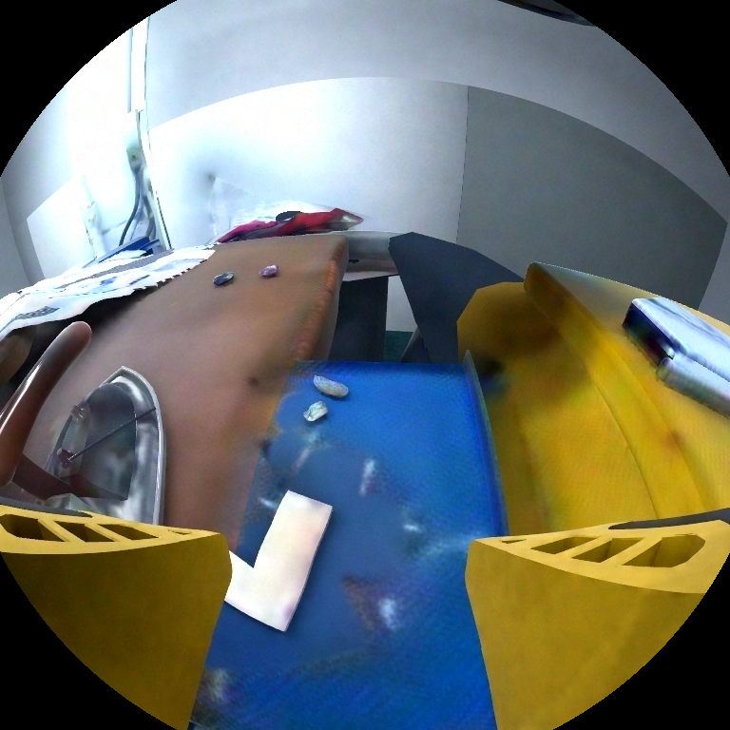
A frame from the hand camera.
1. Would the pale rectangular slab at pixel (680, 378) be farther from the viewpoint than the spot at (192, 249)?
No.
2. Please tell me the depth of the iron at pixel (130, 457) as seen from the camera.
Approx. 13.4 centimetres.
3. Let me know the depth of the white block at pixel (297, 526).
Approx. 13.1 centimetres.
